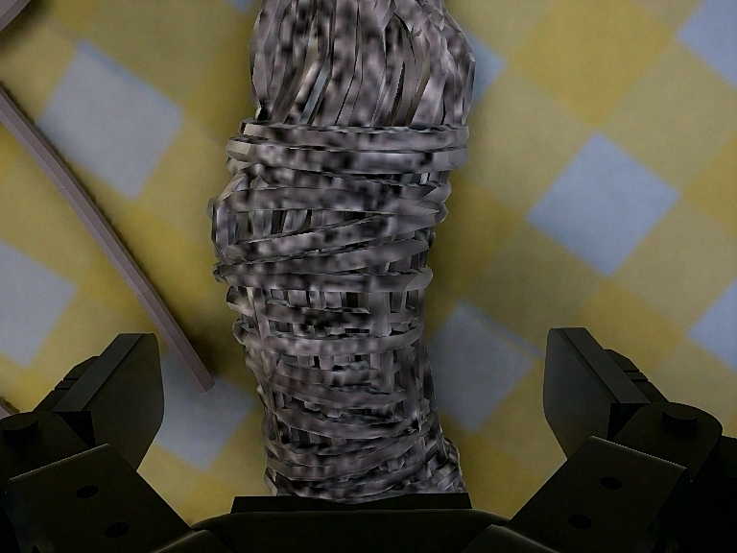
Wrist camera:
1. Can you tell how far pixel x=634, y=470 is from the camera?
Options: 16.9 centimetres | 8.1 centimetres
8.1 centimetres
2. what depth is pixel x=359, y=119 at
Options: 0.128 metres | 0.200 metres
0.128 metres
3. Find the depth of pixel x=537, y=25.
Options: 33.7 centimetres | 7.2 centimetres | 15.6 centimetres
15.6 centimetres
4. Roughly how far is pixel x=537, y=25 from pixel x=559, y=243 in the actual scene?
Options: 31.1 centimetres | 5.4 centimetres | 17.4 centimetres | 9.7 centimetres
5.4 centimetres
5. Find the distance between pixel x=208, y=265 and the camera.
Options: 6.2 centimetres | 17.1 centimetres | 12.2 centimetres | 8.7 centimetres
17.1 centimetres
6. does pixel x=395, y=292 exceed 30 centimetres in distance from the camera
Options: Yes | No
No
